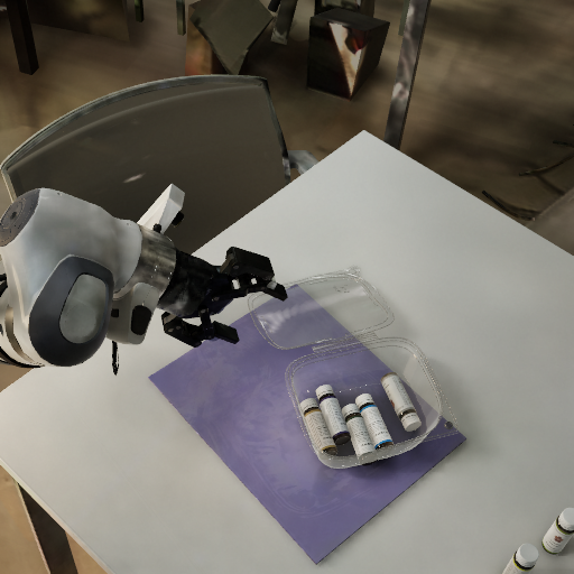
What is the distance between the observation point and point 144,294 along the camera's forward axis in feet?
3.071

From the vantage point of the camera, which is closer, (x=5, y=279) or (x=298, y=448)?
(x=5, y=279)

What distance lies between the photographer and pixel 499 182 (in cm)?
252.3

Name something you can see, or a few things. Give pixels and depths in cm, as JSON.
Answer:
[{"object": "white bottle", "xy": [398, 398], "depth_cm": 109.7}]

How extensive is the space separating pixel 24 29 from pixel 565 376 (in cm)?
204.2

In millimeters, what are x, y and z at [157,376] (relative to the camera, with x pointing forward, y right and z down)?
(1126, -169, 116)

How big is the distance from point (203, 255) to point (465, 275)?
0.389 m

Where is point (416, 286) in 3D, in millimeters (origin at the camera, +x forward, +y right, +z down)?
(1257, 189, -1)

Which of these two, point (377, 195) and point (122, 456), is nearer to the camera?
point (122, 456)

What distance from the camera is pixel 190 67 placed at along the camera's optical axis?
101.93 inches

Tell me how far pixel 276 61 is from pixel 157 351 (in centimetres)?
188.4

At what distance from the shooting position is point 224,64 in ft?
7.341

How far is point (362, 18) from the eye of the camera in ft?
8.834

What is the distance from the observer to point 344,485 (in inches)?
40.99

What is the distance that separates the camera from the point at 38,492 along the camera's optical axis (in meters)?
1.015

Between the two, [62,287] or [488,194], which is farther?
[488,194]

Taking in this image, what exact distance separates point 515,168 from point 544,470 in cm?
164.0

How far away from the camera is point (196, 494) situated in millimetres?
1025
